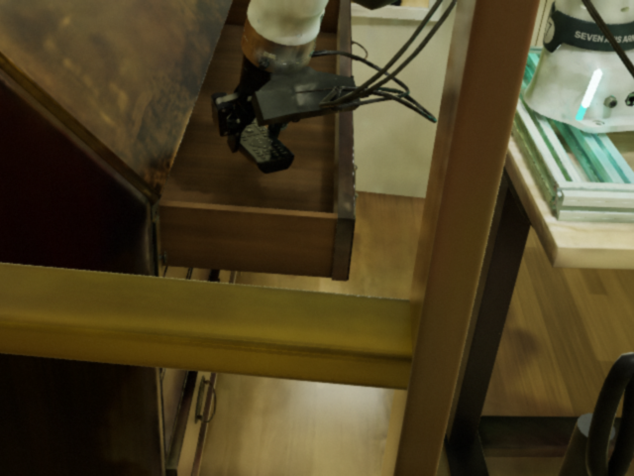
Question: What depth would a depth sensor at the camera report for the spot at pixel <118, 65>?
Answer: 1010 millimetres, roughly.

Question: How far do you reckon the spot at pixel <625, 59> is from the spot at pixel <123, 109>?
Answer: roughly 630 millimetres

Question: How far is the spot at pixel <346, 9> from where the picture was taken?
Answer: Estimated at 1621 millimetres.

